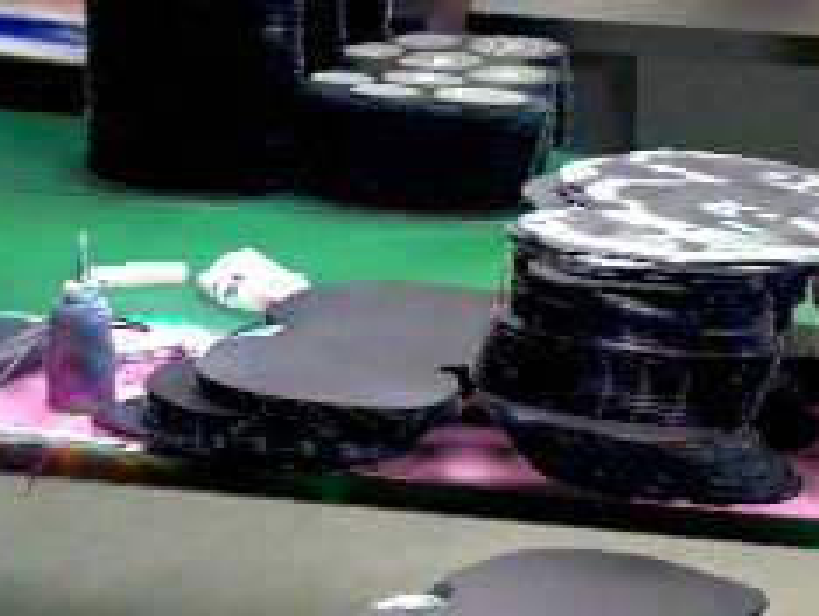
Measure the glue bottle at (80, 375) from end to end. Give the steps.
Physical size ≈ 10.4 cm
Edges: (80, 305), (80, 416)
Size in pixels = 416 − 305 = 111 px
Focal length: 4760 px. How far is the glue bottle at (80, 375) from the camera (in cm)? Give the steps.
Distance = focal length × physical size ÷ size in pixels = 4760 × 10.4 ÷ 111 = 446.0 cm
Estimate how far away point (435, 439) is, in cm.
438.1
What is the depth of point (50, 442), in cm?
434.6
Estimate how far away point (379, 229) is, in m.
5.106
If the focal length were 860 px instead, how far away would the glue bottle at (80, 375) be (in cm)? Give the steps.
Distance = focal length × physical size ÷ size in pixels = 860 × 10.4 ÷ 111 = 80.6 cm
